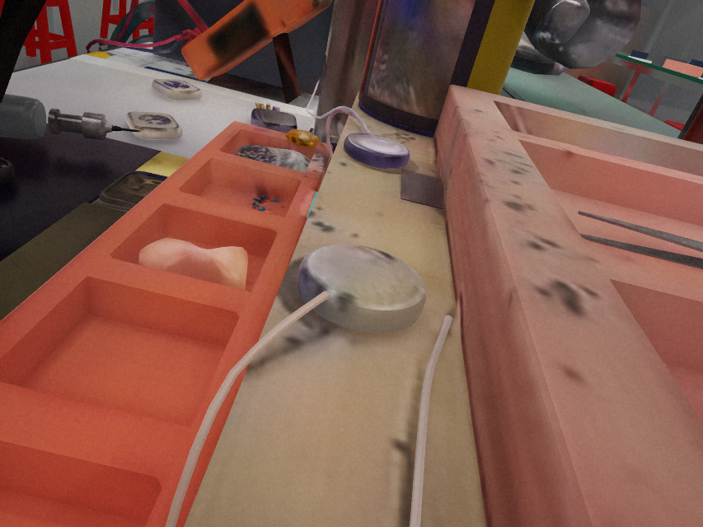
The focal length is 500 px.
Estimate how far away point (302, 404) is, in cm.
10.6
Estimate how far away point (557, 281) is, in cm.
10.2
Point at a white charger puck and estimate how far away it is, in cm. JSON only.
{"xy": [380, 282], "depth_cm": 13.9}
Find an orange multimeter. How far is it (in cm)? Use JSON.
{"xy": [255, 22], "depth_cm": 53.8}
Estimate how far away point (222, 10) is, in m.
0.62
